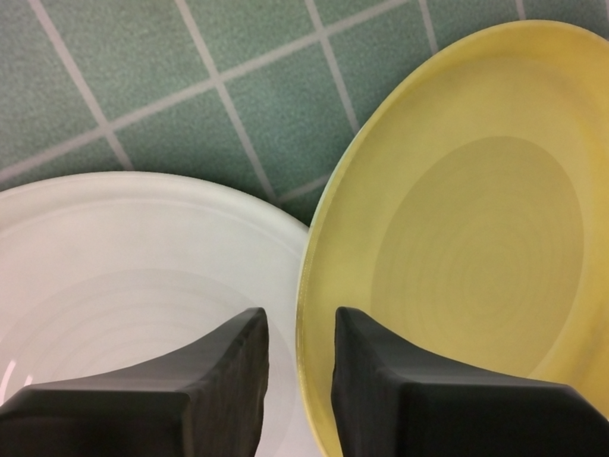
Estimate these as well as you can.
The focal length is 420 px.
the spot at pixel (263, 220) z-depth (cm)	15
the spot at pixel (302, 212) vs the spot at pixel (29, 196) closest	spot at pixel (29, 196)
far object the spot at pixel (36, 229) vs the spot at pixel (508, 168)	spot at pixel (508, 168)
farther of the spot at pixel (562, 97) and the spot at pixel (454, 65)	spot at pixel (562, 97)
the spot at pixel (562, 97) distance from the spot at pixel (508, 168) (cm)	4
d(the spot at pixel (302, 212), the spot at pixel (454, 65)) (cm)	7
